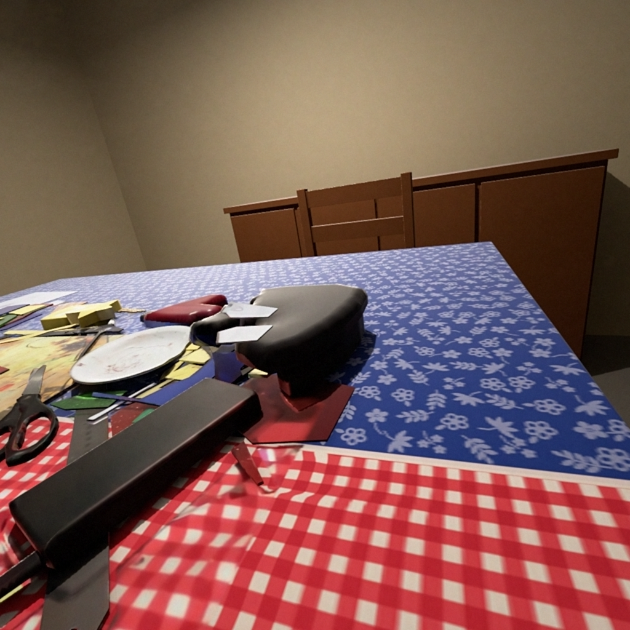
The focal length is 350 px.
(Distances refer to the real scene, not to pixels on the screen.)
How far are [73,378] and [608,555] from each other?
1.533 ft

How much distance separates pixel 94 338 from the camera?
54.3 centimetres

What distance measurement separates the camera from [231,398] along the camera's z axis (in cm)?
29.5

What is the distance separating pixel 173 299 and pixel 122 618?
636mm

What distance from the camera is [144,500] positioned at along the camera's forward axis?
224 millimetres

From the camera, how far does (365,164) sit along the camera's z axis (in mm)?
1907

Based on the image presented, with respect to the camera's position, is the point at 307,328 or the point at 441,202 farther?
the point at 441,202

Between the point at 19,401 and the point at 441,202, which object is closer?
the point at 19,401

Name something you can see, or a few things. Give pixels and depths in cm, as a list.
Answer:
- flat strip (73, 595): 17.6 cm
- dark red sheet (306, 419): 28.2 cm
- scissors (19, 419): 33.7 cm
- white saucer (103, 368): 43.1 cm
- black power adapter (72, 498): 21.6 cm

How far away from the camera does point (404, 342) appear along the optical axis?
0.390 meters

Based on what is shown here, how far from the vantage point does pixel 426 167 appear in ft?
5.888

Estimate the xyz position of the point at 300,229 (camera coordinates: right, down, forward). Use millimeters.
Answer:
(-71, -422, 1697)

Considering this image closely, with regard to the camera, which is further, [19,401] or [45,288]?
[45,288]

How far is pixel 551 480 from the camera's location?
0.655 ft

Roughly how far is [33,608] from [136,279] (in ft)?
3.246

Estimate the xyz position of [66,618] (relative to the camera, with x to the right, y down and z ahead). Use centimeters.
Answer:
(-12.0, 14.7, 16.7)

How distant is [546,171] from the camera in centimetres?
124.9

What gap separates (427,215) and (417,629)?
1.477m
